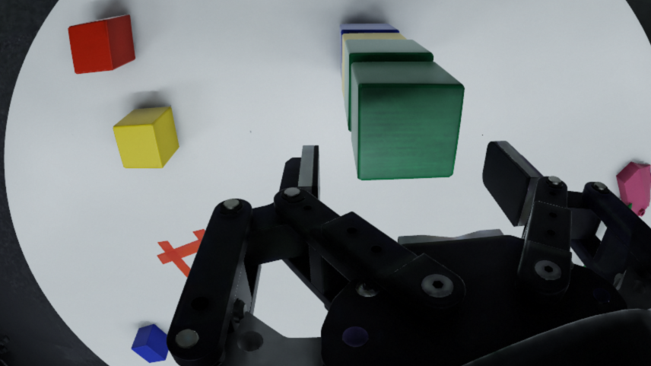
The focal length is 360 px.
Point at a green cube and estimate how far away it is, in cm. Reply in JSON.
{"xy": [403, 115], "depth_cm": 16.3}
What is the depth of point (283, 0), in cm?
32.5
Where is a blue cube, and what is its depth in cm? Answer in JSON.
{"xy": [146, 341], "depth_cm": 49.2}
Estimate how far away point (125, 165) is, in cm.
33.8
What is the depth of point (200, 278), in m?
0.078
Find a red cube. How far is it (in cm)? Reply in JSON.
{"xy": [89, 46], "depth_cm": 28.3}
